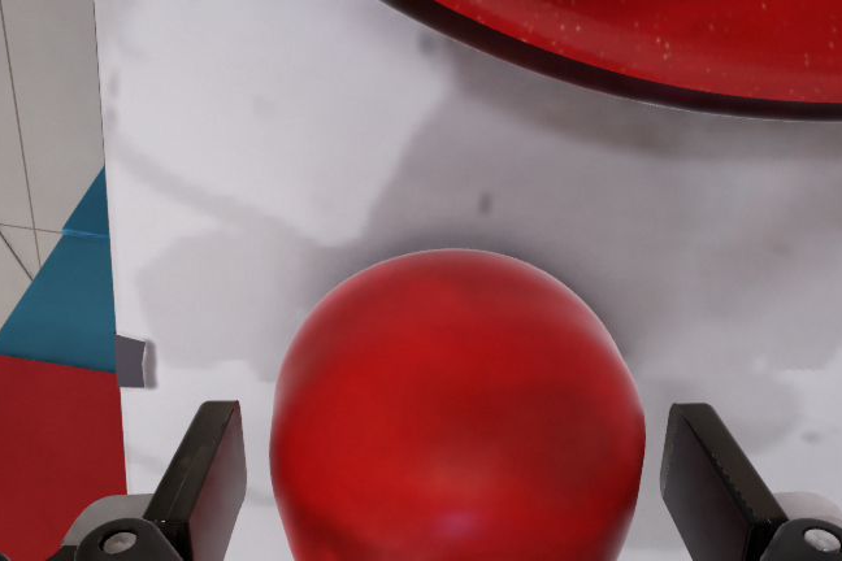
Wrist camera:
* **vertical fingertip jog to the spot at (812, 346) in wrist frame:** 7 millimeters up
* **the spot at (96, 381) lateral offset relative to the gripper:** 214 millimeters to the left
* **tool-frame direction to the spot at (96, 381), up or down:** down
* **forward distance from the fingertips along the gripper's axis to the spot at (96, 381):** 300 millimeters
